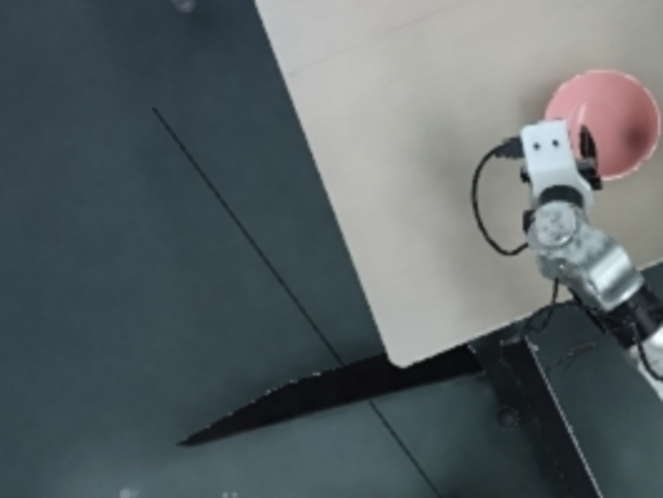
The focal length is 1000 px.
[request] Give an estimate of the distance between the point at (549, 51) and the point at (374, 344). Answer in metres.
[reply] 0.89 m
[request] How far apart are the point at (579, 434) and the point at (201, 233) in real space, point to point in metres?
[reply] 0.86 m
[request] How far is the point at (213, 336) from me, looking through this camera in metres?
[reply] 2.04 m
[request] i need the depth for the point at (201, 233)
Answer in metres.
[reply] 2.09 m
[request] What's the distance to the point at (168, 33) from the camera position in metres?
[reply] 2.20 m
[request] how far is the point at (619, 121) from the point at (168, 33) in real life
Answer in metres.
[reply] 1.28 m
